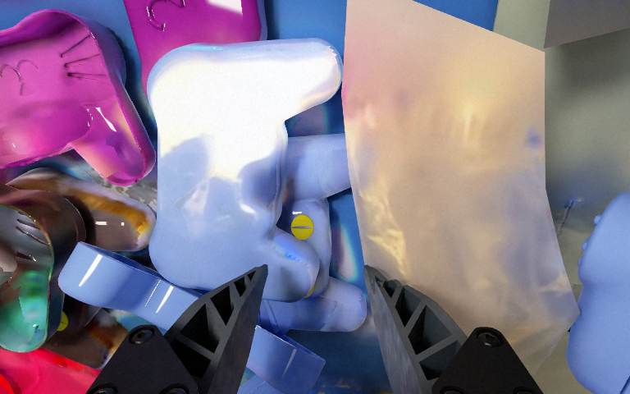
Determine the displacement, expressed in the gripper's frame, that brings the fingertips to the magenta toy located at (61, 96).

13.4 cm left, 6.7 cm up, 6.2 cm forward

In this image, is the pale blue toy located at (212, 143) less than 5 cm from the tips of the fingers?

no

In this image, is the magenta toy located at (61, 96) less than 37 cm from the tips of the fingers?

yes

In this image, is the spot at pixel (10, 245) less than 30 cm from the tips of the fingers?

yes

